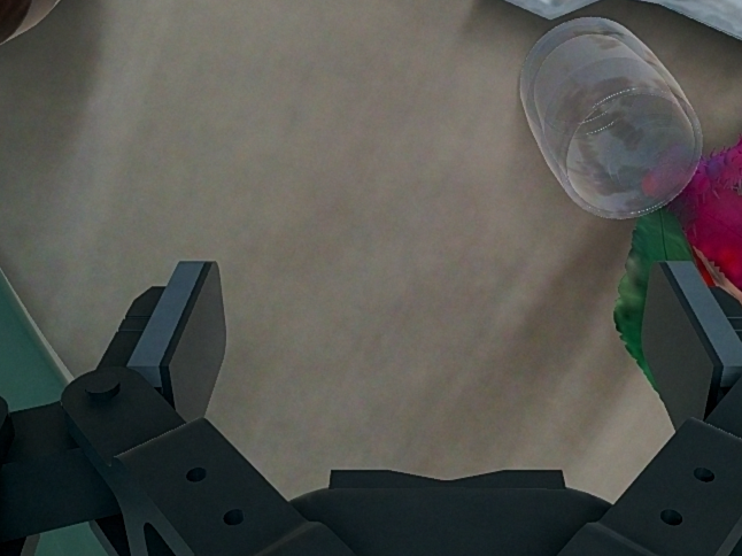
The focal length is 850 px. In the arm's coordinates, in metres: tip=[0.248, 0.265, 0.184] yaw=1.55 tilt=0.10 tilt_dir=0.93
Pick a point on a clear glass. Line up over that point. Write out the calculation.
Clear glass: at (582, 110)
Spot straight below the gripper: (384, 31)
Gap right in the picture ~ 0.060 m
Gap up in the picture ~ -0.007 m
Picture right, in the arm's axes = (cos(yaw), sin(yaw)) = (cos(1.55), sin(1.55)) = (0.021, 1.000)
Picture up, in the arm's axes = (-sin(yaw), cos(yaw)) = (-1.000, 0.021)
Move = gap right * picture right + gap up * picture up = 0.060 * (0.021, 1.000) + (-0.007) * (-1.000, 0.021) = (0.008, 0.060) m
New position = tip + move = (0.248, 0.265) + (0.008, 0.060) = (0.256, 0.325) m
Distance to move = sqrt(0.008**2 + 0.060**2) = 0.061 m
Lined up before the move (within 0.02 m)? 0.061 >= 0.02, so no
